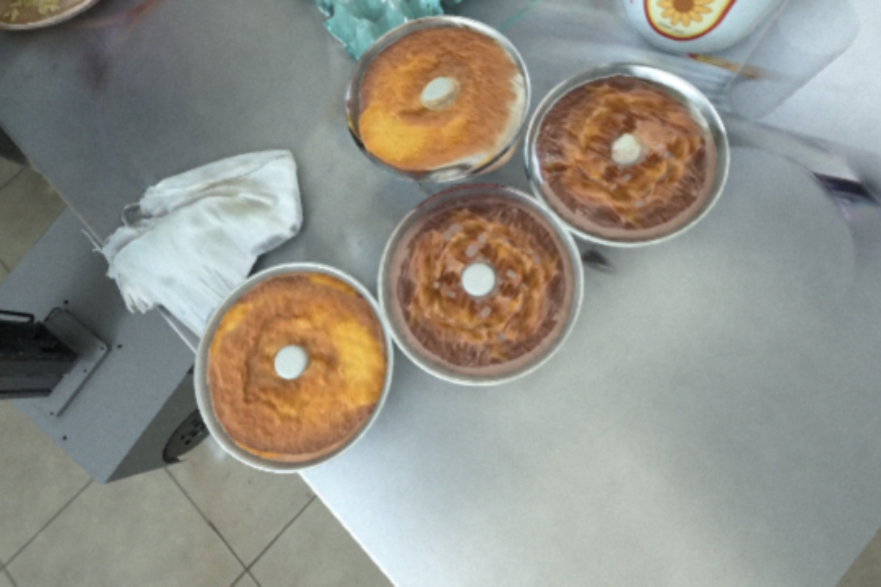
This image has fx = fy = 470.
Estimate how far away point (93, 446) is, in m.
1.044
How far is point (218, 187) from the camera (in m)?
0.566
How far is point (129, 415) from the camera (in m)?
1.052
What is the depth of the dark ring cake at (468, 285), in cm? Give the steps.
Actual size ≈ 18.0 cm
Opposite edges: (388, 285), (575, 285)
Size in pixels = 575 - 388 = 187 px
Depth = focal length · actual size / size in pixels = 470 · 18.0 / 187 = 45.2 cm
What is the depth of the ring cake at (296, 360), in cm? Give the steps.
Actual size ≈ 18.0 cm
Opposite edges: (296, 271), (296, 461)
Size in pixels = 461 - 271 = 190 px
Depth = focal length · actual size / size in pixels = 470 · 18.0 / 190 = 44.5 cm
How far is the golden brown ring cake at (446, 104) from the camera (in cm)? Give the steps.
Actual size ≈ 17.7 cm
Opposite edges: (359, 104), (524, 104)
Size in pixels = 524 - 359 = 165 px
Depth = focal length · actual size / size in pixels = 470 · 17.7 / 165 = 50.4 cm
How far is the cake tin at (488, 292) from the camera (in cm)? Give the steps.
Actual size ≈ 19.7 cm
Opposite edges: (409, 213), (552, 355)
Size in pixels = √((552 - 409)² + (355 - 213)²) = 202 px
Depth = focal length · actual size / size in pixels = 470 · 19.7 / 202 = 45.8 cm
